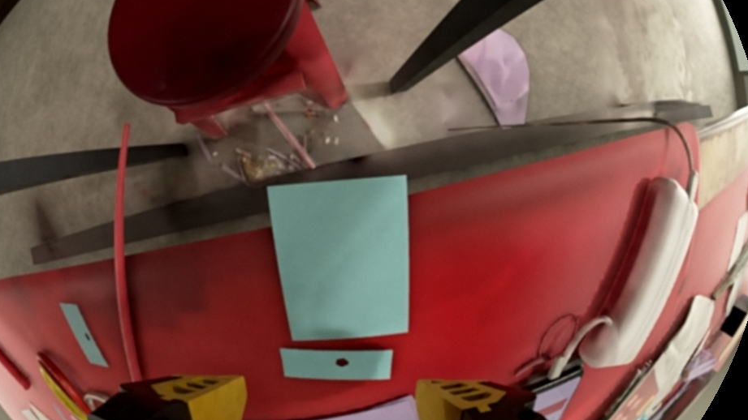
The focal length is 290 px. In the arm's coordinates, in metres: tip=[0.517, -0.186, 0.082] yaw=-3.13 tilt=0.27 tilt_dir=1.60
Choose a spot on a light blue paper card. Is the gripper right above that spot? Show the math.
Light blue paper card: pixel (341, 241)
Going straight down, the gripper lands at: (331, 358)
Offset right in the picture ≈ 0.006 m
Offset up in the picture ≈ 0.073 m
Picture right, in the arm's axes = (cos(yaw), sin(yaw)) = (cos(-3.13), sin(-3.13)) = (-1.000, -0.012)
Picture up, in the arm's axes = (-sin(yaw), cos(yaw)) = (0.012, -1.000)
Move = offset right × picture right + offset up × picture up = 0.006 × (-1.000, -0.012) + 0.073 × (0.012, -1.000) = (-0.005, -0.073) m
New position = tip + move = (0.517, -0.186) + (-0.005, -0.073) = (0.512, -0.259) m
Distance to move = √((-0.005)² + (-0.073)²) = 0.073 m
Lined up (within 0.02 m)? 0.073 ≥ 0.02, so no
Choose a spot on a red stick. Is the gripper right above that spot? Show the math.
Red stick: pixel (132, 363)
Going straight down, the gripper lands at: (331, 358)
Offset right in the picture ≈ -0.144 m
Offset up in the picture ≈ -0.028 m
Picture right, in the arm's axes = (cos(yaw), sin(yaw)) = (cos(-3.13), sin(-3.13)) = (-1.000, -0.012)
Picture up, in the arm's axes = (-sin(yaw), cos(yaw)) = (0.012, -1.000)
Move = offset right × picture right + offset up × picture up = -0.144 × (-1.000, -0.012) + (-0.028) × (0.012, -1.000) = (0.144, 0.030) m
New position = tip + move = (0.517, -0.186) + (0.144, 0.030) = (0.661, -0.156) m
Distance to move = √(0.144² + 0.030²) = 0.147 m
Lined up (within 0.02 m)? 0.147 ≥ 0.02, so no
